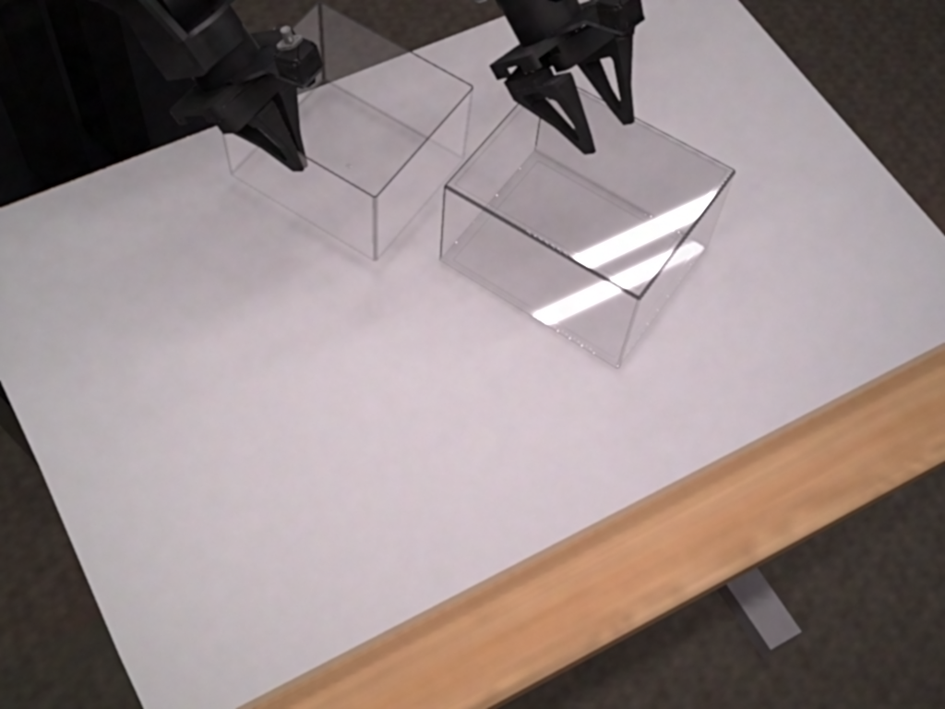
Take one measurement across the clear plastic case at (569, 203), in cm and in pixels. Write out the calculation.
True span ≈ 20.7 cm
Edges: (478, 148), (686, 275)
Span in pixels = √((686 - 478)² + (275 - 148)²) = 244 px
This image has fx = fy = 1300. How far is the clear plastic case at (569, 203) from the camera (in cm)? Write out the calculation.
Distance = focal length · true span / span in pixels = 1300 · 20.7 / 244 = 110.3 cm
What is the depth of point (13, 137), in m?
1.783
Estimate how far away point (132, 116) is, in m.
1.723
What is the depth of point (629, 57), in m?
1.049
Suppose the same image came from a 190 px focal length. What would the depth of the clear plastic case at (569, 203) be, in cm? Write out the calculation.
Distance = focal length · true span / span in pixels = 190 · 20.7 / 244 = 16.1 cm
